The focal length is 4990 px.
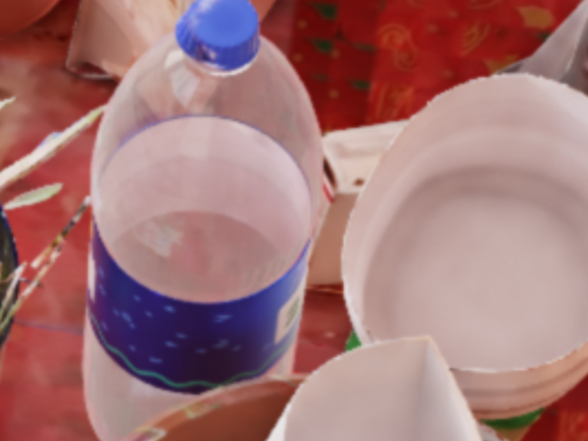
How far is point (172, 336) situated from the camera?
2161 mm

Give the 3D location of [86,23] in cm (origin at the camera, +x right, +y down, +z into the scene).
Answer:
(-9.8, -9.4, 237.2)

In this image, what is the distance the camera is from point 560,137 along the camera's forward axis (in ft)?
7.268

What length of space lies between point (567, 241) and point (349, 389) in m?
0.190

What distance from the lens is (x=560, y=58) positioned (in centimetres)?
234.6

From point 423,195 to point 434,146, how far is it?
0.038 metres

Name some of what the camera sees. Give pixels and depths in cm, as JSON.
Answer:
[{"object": "white container", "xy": [388, 409], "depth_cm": 211.3}]

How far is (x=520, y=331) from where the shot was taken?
2219mm

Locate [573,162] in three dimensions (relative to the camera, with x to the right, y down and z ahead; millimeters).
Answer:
(125, -26, 2227)

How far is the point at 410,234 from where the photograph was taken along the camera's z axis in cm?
224.1

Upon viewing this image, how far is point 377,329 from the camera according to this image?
7.251 feet

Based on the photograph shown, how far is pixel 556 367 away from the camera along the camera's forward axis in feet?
6.929

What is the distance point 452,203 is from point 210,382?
0.478ft

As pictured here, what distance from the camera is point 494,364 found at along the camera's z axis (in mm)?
2210
